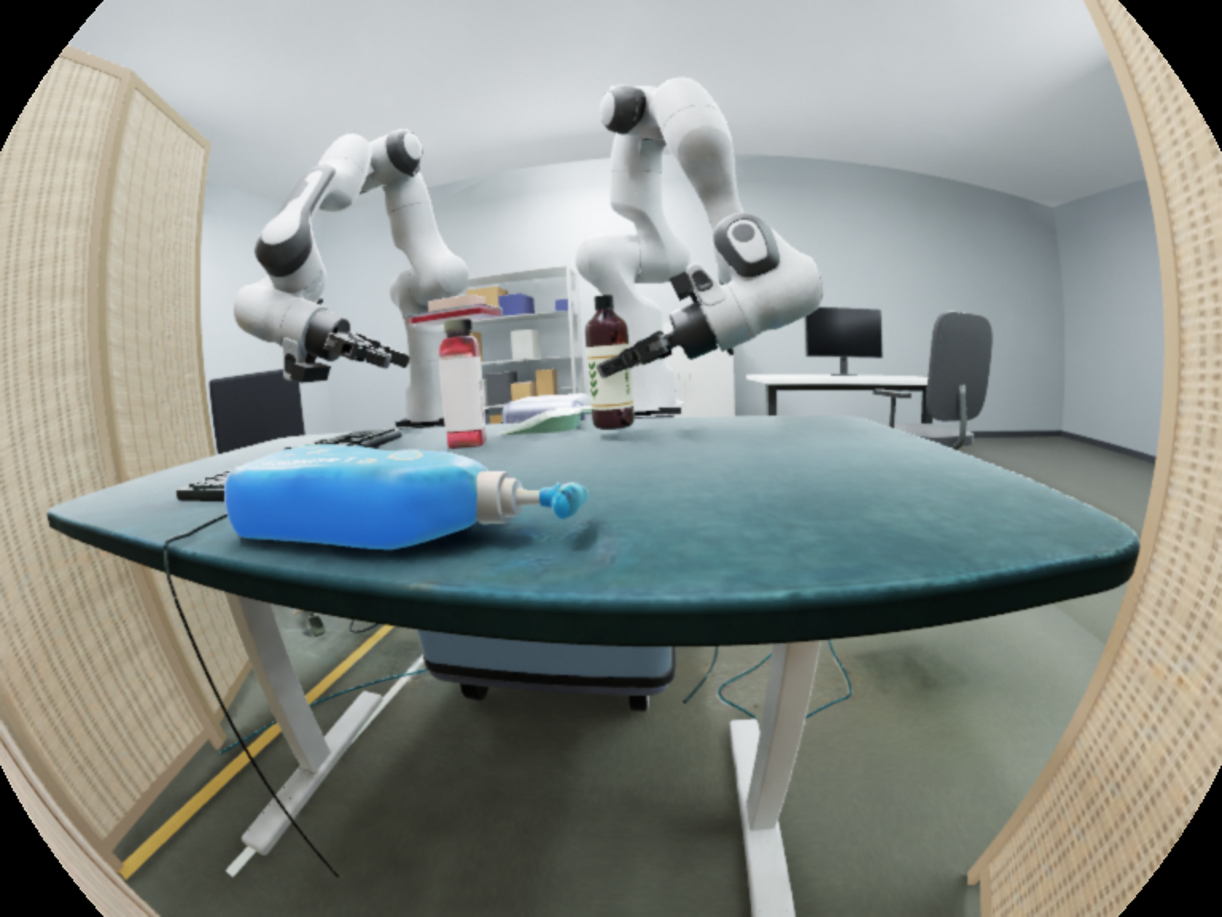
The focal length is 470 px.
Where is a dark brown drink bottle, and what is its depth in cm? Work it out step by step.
Position in the image: (607, 411)
Endpoints: (604, 309), (614, 429)
Apparent size = √((614 - 604)² + (429 - 309)²) = 120 px
Real size ≈ 17.6 cm
Depth = focal length × real size / apparent size = 470 × 17.6 / 120 = 68.9 cm
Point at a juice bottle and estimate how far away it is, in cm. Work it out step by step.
Position in the image: (459, 376)
Endpoints: (456, 331), (467, 447)
Apparent size = √((467 - 456)² + (447 - 331)²) = 117 px
Real size ≈ 17.3 cm
Depth = focal length × real size / apparent size = 470 × 17.3 / 117 = 69.5 cm
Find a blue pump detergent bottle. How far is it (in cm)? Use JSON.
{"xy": [409, 513], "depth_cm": 27.0}
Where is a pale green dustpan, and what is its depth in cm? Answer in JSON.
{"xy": [565, 419], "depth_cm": 78.6}
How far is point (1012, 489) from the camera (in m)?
0.322
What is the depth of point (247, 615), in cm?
68.7
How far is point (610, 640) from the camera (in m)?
0.224
